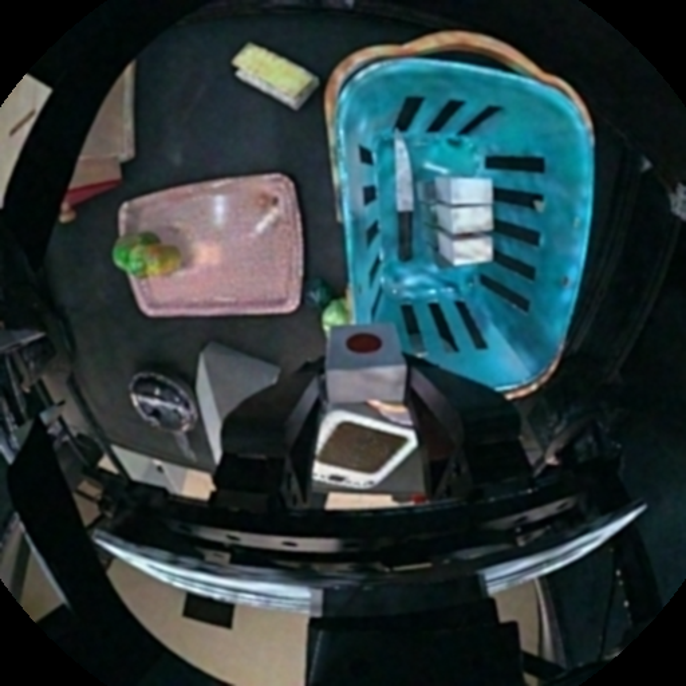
(1) From this vantage point, how far off is the knife at pixel (402, 177) (cm)? Roughly is fine.
Solution: around 23 cm
(2) Estimate depth: the lidded pan at pixel (165, 395). Measure in cm. Roughly is fine.
Solution: around 34 cm
(3) Compute the norm of the vector from the knife at pixel (402, 177) to the lidded pan at pixel (165, 395). Measure in cm. Roughly is fine.
Solution: around 40 cm
